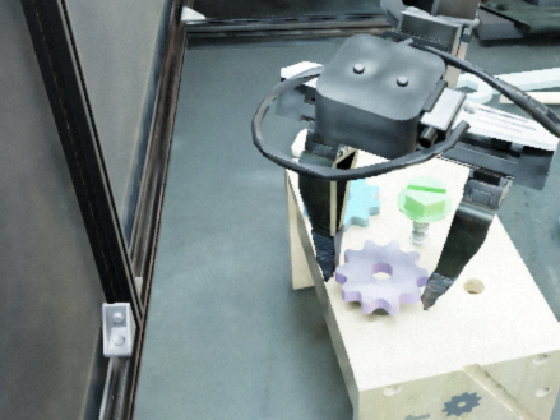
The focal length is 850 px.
Input: Checking: how far is the purple gear near x=368, y=294 from my camera right now?
Output: 0.482 m
Input: what depth is the spot at x=522, y=9 at
Output: 0.922 m
Input: Please report the distance between the lens and the grey wrench near x=546, y=77.
Output: 0.877 m
Input: the spot at x=501, y=270 further than 0.2 m from cam
Reply YES or NO.
Output: YES
Input: Is the spot at x=41, y=156 in excess of 0.2 m from the lens? Reply YES or NO.
Output: YES
Input: Which object has the greater depth, the spot at x=366, y=175 or the spot at x=306, y=350?
Output: the spot at x=306, y=350
Input: Find the depth of the spot at x=200, y=23.
Output: 0.979 m
